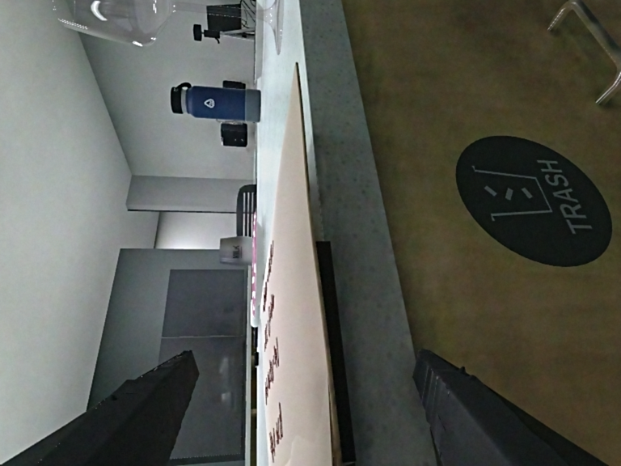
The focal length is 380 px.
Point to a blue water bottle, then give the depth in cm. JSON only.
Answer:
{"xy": [219, 109], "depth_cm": 106.2}

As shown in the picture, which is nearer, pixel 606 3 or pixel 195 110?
pixel 606 3

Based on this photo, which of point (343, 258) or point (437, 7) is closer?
point (343, 258)

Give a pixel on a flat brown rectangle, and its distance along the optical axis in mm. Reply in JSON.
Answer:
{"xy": [314, 352], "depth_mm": 125}

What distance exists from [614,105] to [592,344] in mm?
221

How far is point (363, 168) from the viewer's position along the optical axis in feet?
0.654

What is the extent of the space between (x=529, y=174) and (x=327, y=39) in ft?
0.524

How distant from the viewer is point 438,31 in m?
0.327

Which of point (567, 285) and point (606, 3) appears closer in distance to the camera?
point (567, 285)

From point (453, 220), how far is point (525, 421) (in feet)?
0.496

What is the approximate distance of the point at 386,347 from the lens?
15.1 cm

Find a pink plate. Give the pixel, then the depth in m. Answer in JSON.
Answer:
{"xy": [257, 243], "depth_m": 0.739}

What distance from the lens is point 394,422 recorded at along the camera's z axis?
0.137 m

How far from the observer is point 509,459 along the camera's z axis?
6.9 centimetres

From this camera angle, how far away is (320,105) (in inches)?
8.66

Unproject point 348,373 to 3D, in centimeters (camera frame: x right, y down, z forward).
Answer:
(1.4, 5.3, 14.4)

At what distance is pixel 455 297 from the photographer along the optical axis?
0.195m

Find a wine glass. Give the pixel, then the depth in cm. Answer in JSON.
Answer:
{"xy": [99, 14], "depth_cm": 37.3}

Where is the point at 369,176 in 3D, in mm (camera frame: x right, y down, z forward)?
(31, -29, 197)

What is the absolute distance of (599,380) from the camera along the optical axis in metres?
0.183

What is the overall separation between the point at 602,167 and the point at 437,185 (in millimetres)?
131
